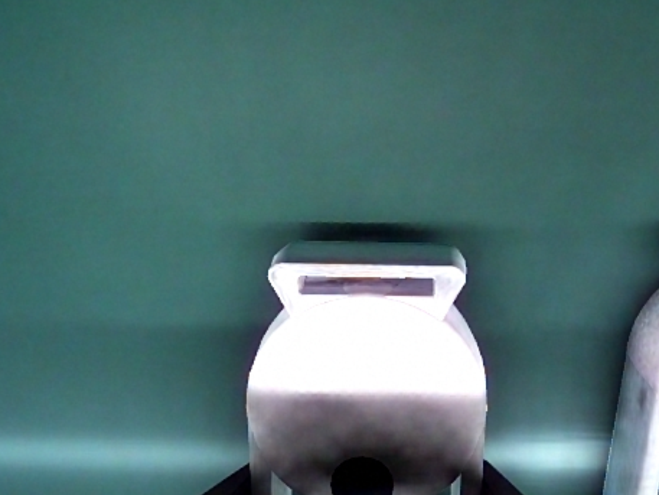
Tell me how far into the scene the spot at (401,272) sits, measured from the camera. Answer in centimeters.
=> around 12.5 centimeters
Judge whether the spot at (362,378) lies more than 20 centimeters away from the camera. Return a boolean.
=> false
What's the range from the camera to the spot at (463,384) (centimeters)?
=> around 13.0 centimeters
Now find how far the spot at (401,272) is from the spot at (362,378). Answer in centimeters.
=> around 2.5 centimeters
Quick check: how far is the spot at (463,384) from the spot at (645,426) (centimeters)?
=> around 4.9 centimeters
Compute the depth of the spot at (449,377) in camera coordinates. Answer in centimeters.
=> around 13.0 centimeters
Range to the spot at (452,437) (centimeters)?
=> around 13.3 centimeters
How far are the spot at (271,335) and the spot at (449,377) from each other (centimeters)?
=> around 3.9 centimeters
